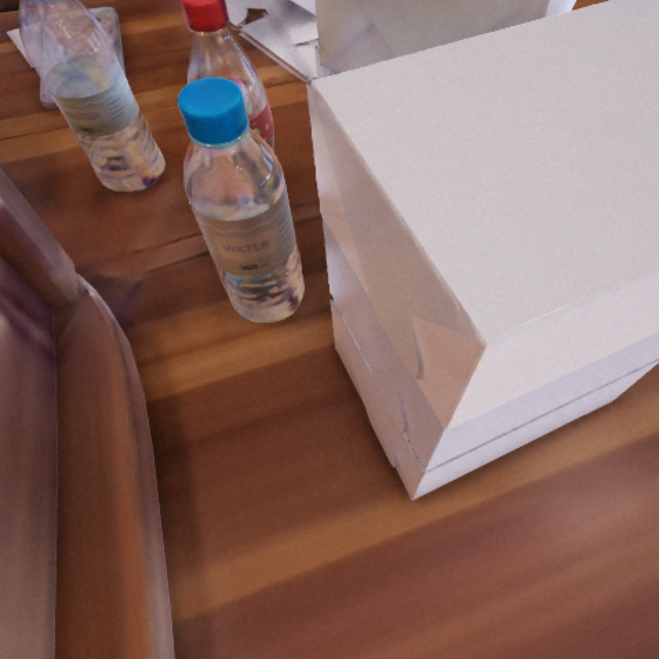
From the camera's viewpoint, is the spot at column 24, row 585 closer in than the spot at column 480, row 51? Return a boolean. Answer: false
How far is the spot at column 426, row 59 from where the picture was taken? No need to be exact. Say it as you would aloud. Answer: eighteen centimetres
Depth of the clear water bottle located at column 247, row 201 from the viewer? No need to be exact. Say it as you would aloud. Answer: twenty-seven centimetres
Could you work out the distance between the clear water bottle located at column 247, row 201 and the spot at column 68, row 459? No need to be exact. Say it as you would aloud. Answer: eighteen centimetres
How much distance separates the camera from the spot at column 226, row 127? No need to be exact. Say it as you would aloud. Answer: twenty-four centimetres
